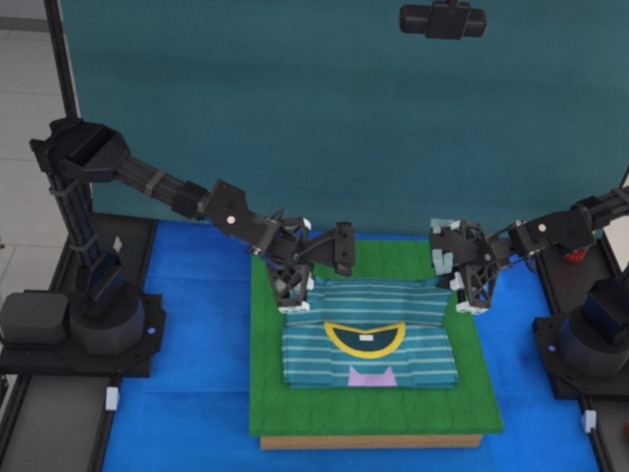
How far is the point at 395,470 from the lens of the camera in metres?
1.24

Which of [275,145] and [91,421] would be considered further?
[275,145]

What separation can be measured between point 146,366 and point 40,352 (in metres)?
0.20

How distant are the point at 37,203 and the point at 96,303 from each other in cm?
169.8

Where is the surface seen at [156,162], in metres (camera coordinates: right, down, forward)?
(-0.347, -0.161, 1.570)

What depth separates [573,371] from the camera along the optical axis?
137.7cm

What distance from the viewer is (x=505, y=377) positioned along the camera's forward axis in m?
1.40

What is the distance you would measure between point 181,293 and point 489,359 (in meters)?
0.65

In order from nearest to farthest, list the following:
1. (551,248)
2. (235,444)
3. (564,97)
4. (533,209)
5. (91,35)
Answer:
1. (551,248)
2. (235,444)
3. (91,35)
4. (564,97)
5. (533,209)

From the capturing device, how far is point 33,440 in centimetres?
123.1

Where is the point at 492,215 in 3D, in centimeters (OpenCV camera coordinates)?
(41.5, -4.8, 166.3)

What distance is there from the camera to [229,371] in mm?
1365

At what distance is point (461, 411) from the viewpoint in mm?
1224

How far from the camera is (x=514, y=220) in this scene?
5.479 feet

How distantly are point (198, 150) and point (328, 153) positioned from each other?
0.933 feet

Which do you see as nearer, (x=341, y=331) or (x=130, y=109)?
(x=341, y=331)

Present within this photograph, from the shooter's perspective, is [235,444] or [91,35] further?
[91,35]

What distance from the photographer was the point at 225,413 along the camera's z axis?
1296 millimetres

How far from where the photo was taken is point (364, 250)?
4.914ft

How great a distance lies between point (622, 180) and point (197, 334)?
3.324 feet

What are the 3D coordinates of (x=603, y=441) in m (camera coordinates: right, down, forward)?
(0.523, 0.371, 1.291)

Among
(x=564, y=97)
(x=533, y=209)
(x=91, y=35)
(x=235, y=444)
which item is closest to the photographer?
(x=235, y=444)

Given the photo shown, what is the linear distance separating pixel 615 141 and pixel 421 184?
1.383 feet
